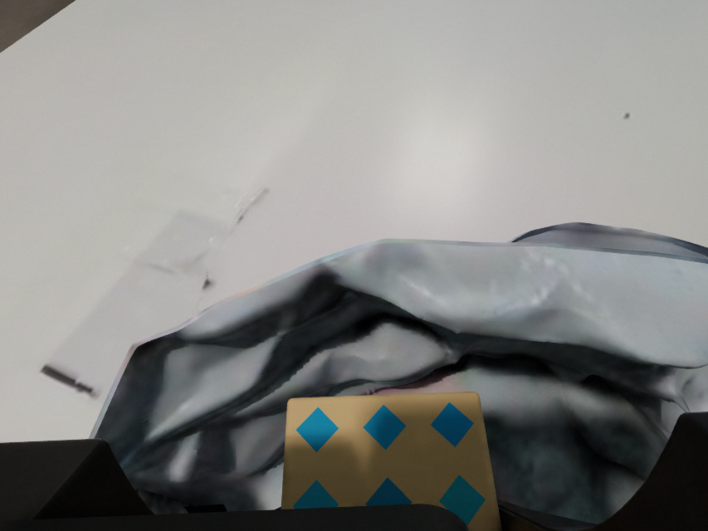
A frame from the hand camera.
### Please tell me the depth of pixel (641, 323) as seen from the camera.
Around 12.7 centimetres.

### whether pixel (289, 374) is farther from the viewer than pixel (383, 270)
Yes or no?
yes

### What distance separates pixel (289, 374) from pixel (641, 323)?
Close to 14.4 centimetres.

### Depth estimate for pixel (303, 336), please.
Approximately 19.4 centimetres.

### What distance is pixel (373, 267) from the camera at?
Estimated at 15.3 centimetres.

